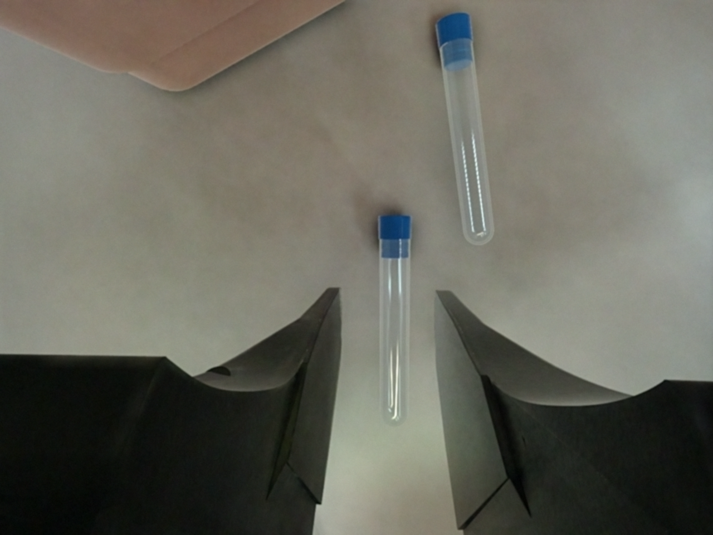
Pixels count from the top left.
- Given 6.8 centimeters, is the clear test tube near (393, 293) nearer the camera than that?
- no
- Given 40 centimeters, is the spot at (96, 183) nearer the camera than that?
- yes
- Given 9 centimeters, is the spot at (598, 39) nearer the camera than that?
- no
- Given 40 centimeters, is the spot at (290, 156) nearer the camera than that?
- yes
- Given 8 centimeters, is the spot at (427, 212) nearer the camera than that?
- no
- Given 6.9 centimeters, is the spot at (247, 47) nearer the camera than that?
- no
